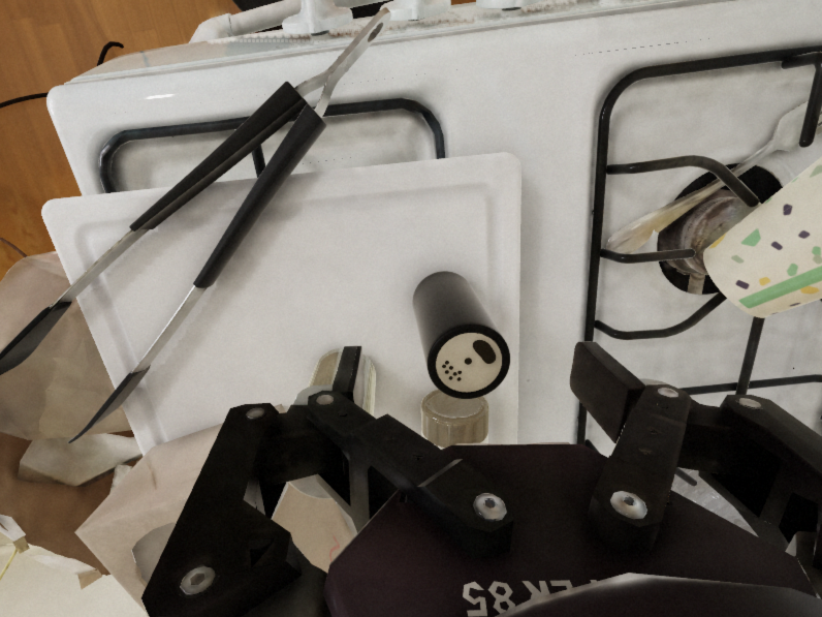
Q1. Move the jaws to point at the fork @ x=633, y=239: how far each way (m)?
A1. Right 0.159 m and up 0.022 m

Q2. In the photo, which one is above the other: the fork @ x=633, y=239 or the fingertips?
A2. The fork @ x=633, y=239

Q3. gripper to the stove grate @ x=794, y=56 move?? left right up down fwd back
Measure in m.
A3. Right 0.219 m, up 0.138 m and forward 0.132 m

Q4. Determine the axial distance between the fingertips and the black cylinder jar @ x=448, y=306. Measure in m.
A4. ~0.028 m

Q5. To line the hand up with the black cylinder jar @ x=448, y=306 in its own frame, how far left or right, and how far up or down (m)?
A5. Left 0.003 m and up 0.012 m

